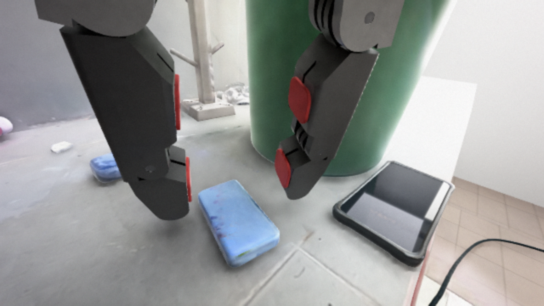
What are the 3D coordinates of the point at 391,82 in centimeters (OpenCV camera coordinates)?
(13.2, -7.8, 24.3)

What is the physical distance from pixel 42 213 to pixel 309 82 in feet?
0.932

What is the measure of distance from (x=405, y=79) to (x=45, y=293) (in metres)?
0.374

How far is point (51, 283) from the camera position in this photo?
16.2cm

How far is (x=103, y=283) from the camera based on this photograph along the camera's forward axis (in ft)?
0.539

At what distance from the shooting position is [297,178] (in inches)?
7.80

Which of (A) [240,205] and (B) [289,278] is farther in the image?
(A) [240,205]

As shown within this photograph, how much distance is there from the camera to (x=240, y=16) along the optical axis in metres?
0.594

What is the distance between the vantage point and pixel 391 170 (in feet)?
1.059

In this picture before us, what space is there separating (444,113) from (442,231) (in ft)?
4.125

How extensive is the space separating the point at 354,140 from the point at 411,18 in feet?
0.441

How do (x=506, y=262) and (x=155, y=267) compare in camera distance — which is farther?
(x=506, y=262)

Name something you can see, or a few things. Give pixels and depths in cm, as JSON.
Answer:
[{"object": "small white scrap", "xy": [59, 149], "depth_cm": 31.7}, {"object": "light blue soap bar", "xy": [229, 205], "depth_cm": 22.2}, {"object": "dark hose", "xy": [448, 278], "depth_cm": 109.2}, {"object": "wooden peg stand", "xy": [201, 25], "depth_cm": 41.8}, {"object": "black phone", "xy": [403, 220], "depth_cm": 23.1}]

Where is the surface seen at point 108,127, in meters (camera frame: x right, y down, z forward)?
(-0.086, -0.014, 0.115)

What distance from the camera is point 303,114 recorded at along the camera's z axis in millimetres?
156

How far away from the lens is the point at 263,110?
0.303 m

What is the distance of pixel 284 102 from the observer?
0.893 feet

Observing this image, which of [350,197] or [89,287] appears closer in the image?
[89,287]
